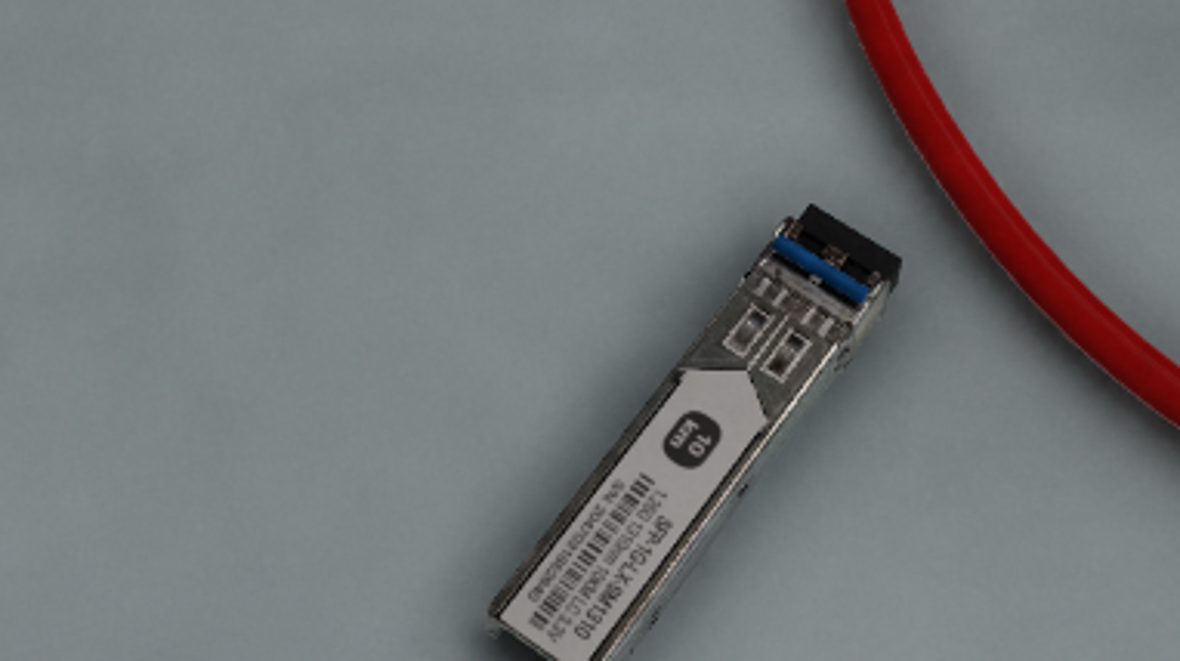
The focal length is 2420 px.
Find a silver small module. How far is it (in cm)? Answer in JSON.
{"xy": [801, 344], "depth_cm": 26.3}
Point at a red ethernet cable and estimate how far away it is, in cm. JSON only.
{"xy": [1070, 310], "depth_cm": 27.2}
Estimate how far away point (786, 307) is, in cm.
26.5
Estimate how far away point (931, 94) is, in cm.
28.8
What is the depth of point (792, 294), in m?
0.27
